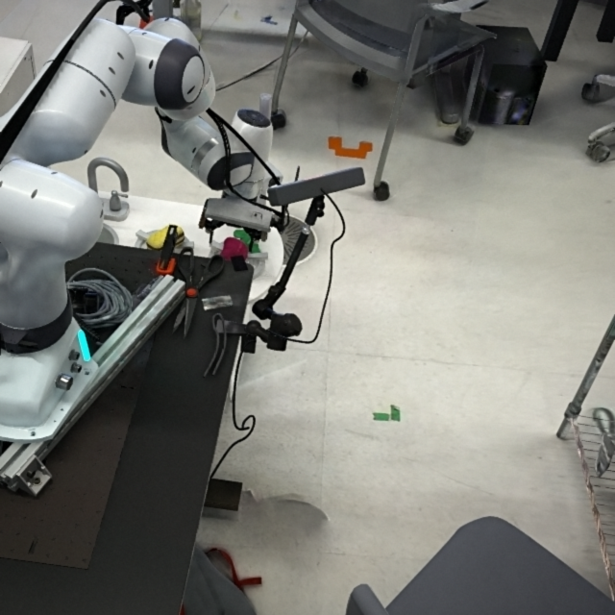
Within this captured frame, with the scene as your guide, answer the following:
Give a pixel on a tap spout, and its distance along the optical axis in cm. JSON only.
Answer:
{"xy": [110, 162], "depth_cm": 198.1}

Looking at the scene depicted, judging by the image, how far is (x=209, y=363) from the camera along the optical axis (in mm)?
1503

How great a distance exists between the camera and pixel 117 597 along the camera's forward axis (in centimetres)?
121.4

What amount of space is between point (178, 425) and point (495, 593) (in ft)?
1.98

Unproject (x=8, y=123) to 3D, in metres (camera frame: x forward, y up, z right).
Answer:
(1.121, 0.232, -0.377)

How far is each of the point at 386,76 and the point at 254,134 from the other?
1.10 metres

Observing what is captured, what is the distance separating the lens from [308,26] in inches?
110.93

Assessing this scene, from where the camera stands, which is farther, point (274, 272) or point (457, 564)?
point (274, 272)

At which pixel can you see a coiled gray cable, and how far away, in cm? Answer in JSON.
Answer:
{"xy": [117, 299], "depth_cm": 156.1}

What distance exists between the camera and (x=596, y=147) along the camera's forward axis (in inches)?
123.33

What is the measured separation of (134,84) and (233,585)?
3.733ft

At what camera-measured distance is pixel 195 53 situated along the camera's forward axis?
1322 mm

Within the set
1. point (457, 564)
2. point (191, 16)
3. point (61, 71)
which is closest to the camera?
point (61, 71)

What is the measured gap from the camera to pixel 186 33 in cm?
141.5

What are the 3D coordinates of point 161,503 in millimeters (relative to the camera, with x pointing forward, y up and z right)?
(1317, -289, -215)

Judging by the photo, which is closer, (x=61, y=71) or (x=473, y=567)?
(x=61, y=71)

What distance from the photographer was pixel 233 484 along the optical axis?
6.902 feet

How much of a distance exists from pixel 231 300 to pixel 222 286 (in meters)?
0.04

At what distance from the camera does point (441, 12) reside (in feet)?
8.30
